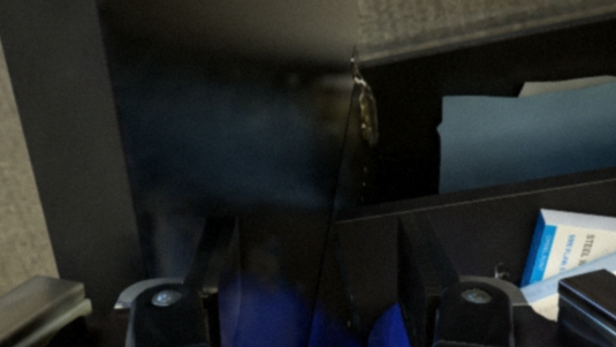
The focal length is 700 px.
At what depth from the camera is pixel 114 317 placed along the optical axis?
4.77 inches

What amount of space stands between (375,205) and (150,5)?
15.93 inches

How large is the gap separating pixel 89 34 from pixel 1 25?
0.051ft

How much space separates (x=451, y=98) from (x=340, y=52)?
0.257 m

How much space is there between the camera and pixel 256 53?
0.247m

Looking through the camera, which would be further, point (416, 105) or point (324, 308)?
point (416, 105)

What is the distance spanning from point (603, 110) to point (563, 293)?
74.4 centimetres

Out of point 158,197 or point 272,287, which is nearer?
point 158,197

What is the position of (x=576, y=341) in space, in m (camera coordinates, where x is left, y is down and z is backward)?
(-0.041, 0.026, -0.106)

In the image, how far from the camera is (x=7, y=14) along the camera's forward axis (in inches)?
4.74

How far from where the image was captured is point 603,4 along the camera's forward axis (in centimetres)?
89.4

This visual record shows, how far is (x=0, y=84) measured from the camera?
105.1cm

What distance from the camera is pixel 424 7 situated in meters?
0.924

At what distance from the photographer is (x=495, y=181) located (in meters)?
0.846

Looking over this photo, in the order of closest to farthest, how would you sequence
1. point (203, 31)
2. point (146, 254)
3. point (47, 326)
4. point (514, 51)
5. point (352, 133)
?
point (47, 326) < point (146, 254) < point (203, 31) < point (352, 133) < point (514, 51)

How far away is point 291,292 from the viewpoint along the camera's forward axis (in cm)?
33.5

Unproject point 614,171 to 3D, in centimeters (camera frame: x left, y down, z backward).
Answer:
(-21.7, -0.2, -49.3)

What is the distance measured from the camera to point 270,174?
27.5 centimetres

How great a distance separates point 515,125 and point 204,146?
0.686m

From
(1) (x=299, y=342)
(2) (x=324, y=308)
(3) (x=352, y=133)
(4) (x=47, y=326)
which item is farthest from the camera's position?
(3) (x=352, y=133)

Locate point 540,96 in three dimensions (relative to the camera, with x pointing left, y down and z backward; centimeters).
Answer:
(-26.5, -8.8, -79.2)

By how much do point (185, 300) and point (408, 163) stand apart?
2.587 ft

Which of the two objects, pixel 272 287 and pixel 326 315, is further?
pixel 326 315
